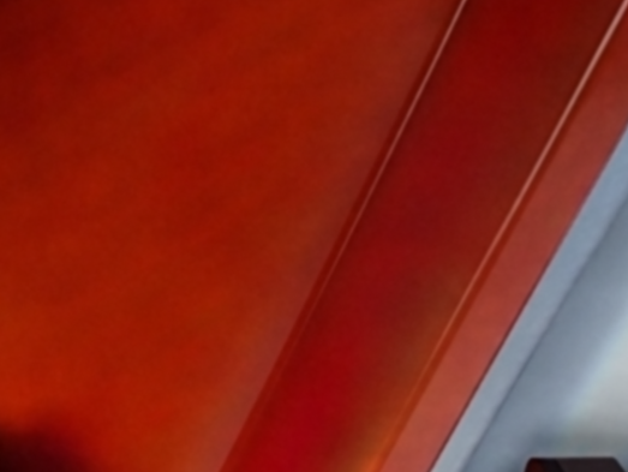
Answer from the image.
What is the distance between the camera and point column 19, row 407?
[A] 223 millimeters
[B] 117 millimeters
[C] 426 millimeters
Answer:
A
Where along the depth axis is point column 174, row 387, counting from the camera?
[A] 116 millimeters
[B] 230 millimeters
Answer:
B
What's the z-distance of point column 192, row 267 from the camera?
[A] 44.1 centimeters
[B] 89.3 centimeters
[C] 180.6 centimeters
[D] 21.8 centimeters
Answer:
D
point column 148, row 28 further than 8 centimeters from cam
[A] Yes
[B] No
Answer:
A
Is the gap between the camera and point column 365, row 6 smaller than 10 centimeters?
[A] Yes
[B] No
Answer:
B
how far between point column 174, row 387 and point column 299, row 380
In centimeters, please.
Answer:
1.6 centimeters
